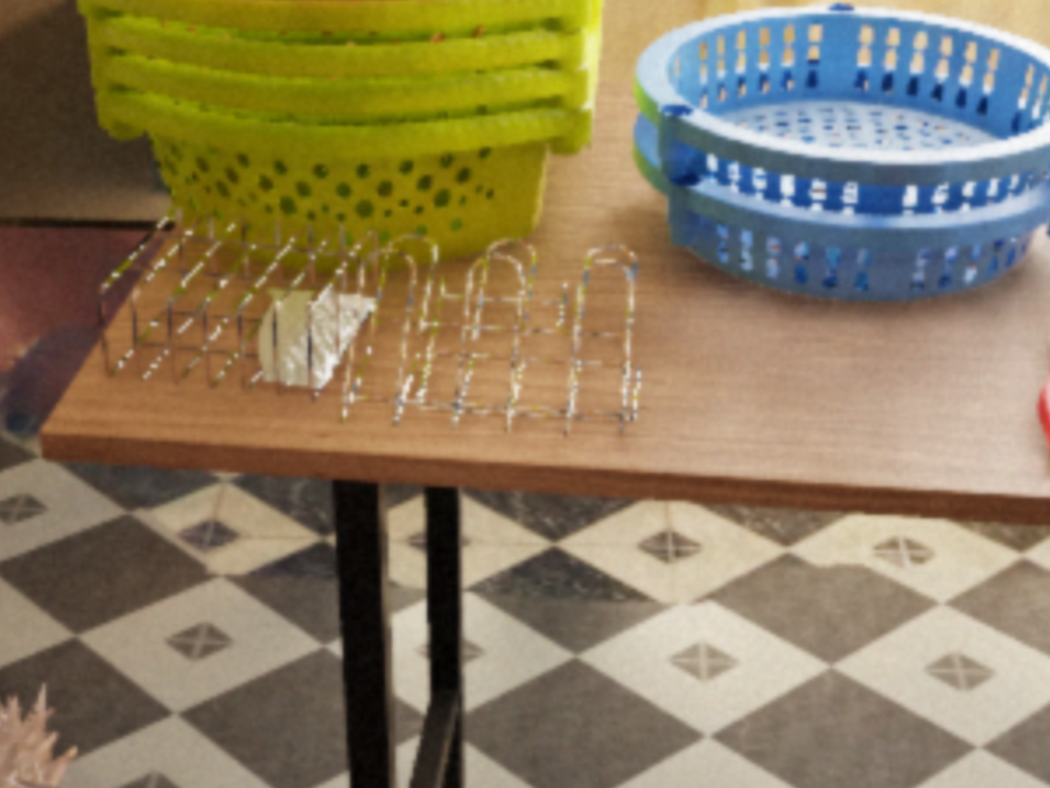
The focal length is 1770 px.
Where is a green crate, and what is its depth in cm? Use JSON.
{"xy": [271, 103], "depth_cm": 102.4}
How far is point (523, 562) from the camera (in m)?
2.109
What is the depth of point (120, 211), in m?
2.167
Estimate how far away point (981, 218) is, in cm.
105.3
